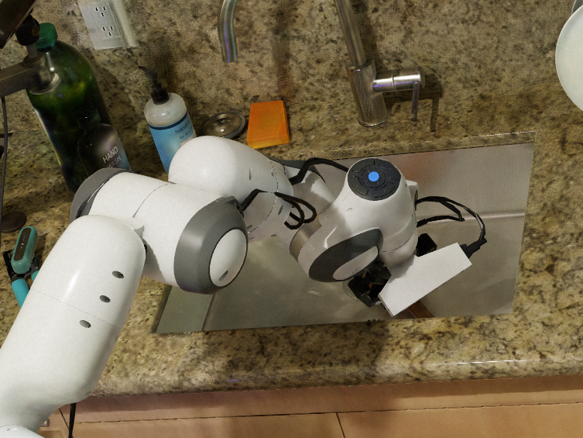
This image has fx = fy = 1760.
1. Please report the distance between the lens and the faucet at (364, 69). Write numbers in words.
two hundred sixty-seven centimetres
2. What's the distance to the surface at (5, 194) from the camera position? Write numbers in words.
two hundred eighty-four centimetres
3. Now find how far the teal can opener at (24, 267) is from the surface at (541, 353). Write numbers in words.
eighty-one centimetres
